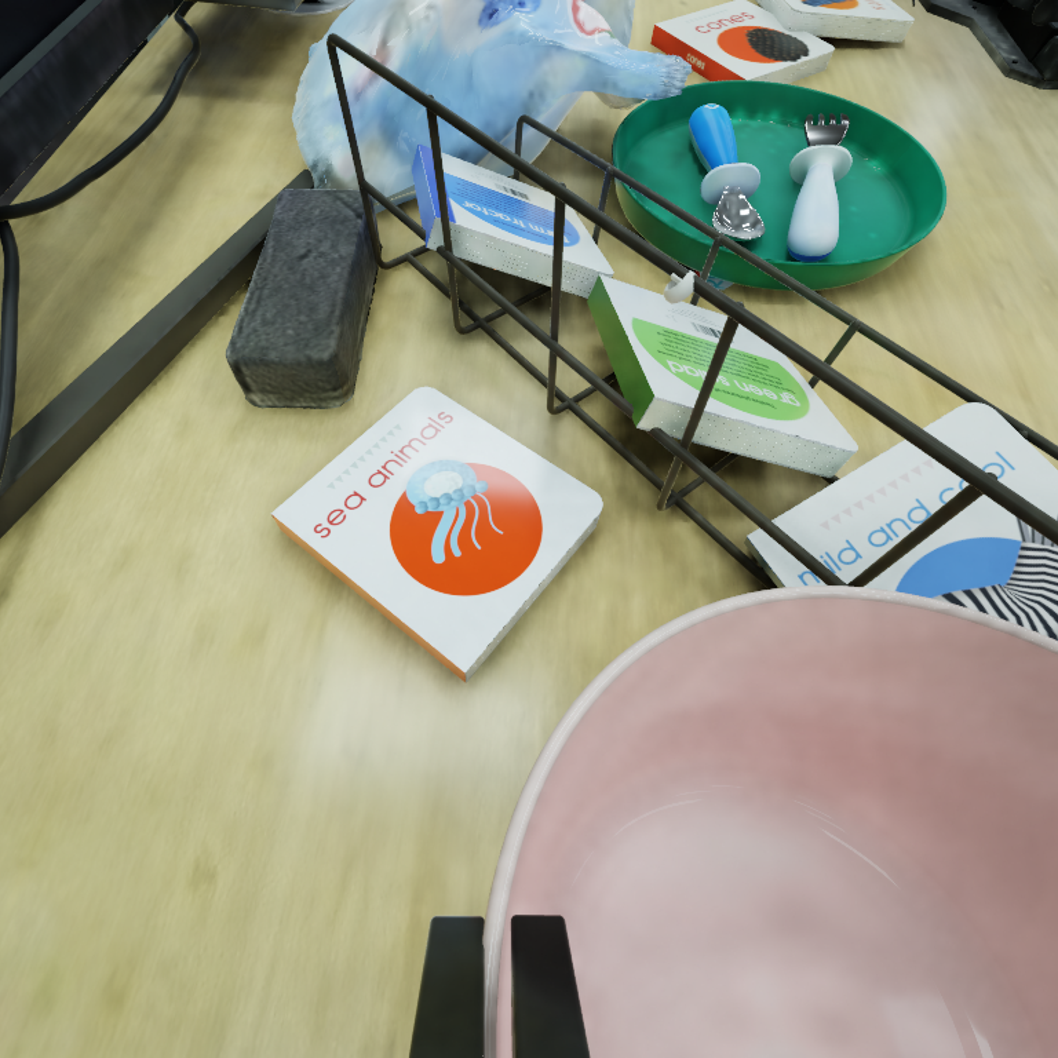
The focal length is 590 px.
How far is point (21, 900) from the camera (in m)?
0.18
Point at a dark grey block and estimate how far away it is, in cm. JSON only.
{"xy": [312, 345], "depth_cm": 25.2}
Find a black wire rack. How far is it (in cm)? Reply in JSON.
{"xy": [683, 278], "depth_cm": 15.2}
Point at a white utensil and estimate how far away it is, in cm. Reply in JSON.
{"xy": [828, 159], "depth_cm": 33.4}
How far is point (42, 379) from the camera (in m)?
0.28
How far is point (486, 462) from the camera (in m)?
0.24
